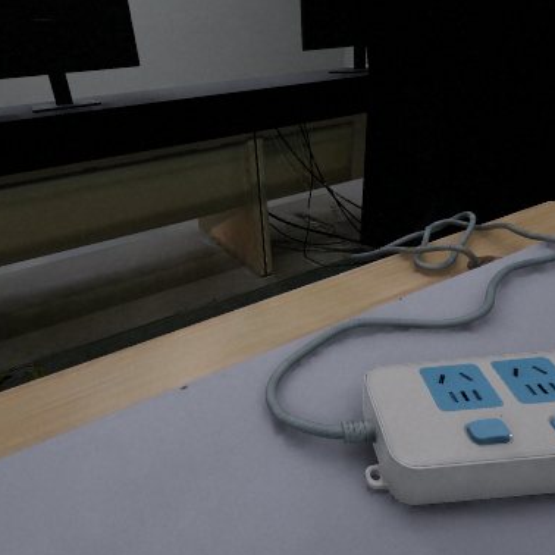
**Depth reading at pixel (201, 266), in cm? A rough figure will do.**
Looks like 200 cm.

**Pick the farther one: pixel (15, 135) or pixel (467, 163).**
That would be pixel (467, 163).

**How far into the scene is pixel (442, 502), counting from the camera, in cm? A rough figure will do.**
Depth: 22 cm.

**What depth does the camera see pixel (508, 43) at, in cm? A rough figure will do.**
Estimated at 138 cm.

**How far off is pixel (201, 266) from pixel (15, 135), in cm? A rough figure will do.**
Roughly 97 cm.

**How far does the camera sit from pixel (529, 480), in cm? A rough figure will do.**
Estimated at 21 cm.

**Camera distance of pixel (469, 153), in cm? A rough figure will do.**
It's 138 cm away.

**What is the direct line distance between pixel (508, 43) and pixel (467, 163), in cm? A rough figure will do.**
Close to 40 cm.

